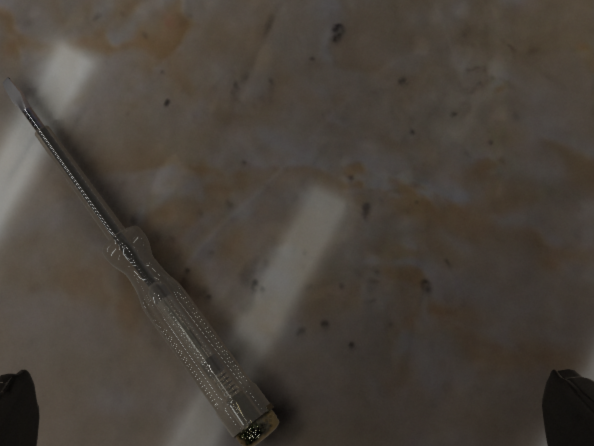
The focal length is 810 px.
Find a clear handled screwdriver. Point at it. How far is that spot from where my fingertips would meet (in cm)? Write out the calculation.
Where the fingertips would meet: pixel (295, 357), depth ≈ 13.9 cm
Clear handled screwdriver: pixel (256, 411), depth ≈ 23.1 cm
Ahead = object depth − fingertip depth = 23.1 − 13.9 = 9.2 cm
Right of the fingertips ≈ -1.5 cm
Down from the fingertips ≈ 3.4 cm
Straight-line distance = √(ahead² + right² + down²) = √(9.2² + (-1.5)² + 3.4²) = 9.9 cm
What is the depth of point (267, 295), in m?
0.25
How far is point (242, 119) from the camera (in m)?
0.25
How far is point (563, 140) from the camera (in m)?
0.24
